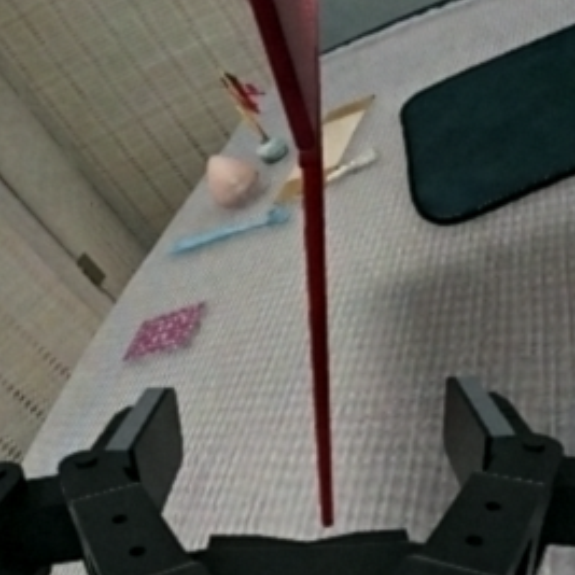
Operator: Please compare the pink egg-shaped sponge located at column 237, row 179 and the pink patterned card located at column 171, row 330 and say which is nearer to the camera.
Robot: The pink patterned card
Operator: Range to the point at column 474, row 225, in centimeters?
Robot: 42.6 cm
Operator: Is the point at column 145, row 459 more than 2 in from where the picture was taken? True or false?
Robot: True
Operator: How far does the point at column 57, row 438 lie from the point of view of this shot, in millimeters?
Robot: 558 mm
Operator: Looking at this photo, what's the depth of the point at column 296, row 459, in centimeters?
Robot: 35.5 cm
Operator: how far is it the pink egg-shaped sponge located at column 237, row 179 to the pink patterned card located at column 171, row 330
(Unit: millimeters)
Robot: 215 mm
